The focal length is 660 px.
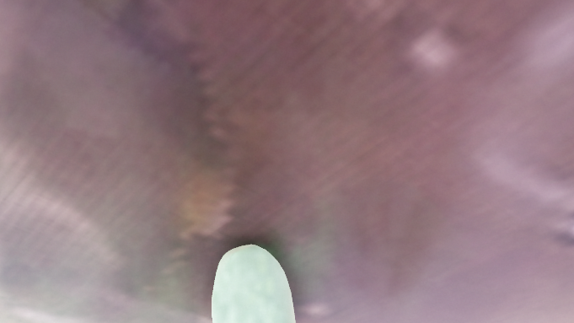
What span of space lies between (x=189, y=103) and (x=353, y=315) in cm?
4.8

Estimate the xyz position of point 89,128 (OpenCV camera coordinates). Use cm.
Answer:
(-2.0, -0.3, 6.7)

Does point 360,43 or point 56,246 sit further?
point 56,246

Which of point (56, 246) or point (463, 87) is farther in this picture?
point (56, 246)

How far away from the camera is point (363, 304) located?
0.094 meters

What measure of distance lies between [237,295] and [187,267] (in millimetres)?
17

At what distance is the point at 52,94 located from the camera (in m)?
0.063

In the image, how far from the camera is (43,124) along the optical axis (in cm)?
6.7

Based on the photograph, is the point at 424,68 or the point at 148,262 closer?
the point at 424,68

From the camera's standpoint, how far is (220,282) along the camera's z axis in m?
0.075

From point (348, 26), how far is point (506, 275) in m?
0.047

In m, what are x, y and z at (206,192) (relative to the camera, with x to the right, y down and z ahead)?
(-0.009, 0.004, 0.075)

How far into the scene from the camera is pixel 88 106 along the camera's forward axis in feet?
0.211

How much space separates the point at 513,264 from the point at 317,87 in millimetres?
40

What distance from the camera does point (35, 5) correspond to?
0.180ft

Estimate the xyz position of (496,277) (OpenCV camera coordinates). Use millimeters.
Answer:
(27, 15, 86)

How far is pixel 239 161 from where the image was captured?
0.070m

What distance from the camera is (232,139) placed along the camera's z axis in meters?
0.067

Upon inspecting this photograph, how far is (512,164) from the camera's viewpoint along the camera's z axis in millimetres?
68

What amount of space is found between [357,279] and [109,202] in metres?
0.034
